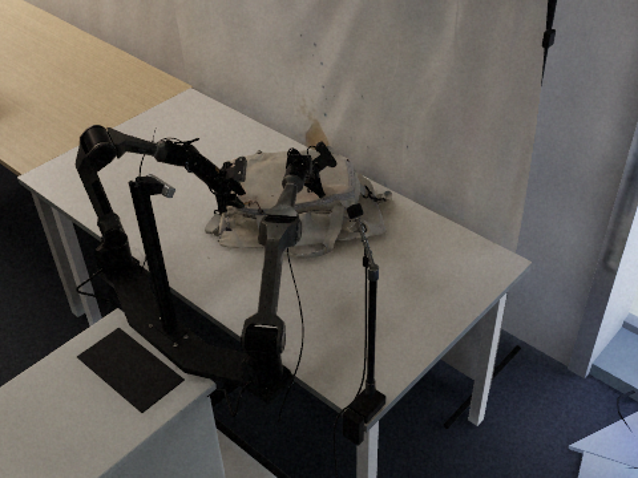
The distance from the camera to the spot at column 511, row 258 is 2.27 metres.
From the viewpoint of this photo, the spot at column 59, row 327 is 3.14 metres away.
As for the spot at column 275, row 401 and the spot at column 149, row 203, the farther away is the spot at column 275, row 401.
